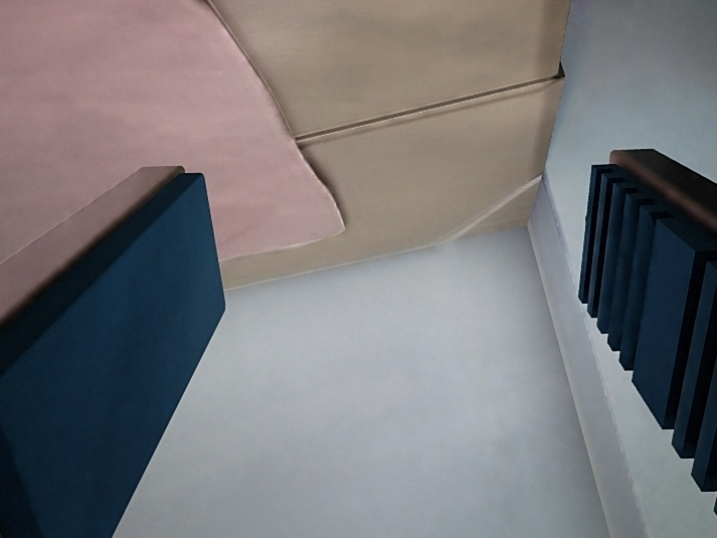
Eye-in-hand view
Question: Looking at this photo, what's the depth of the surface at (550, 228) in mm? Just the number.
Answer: 675

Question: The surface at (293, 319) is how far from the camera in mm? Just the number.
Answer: 884

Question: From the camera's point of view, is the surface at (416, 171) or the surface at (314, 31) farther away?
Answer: surface at (416, 171)

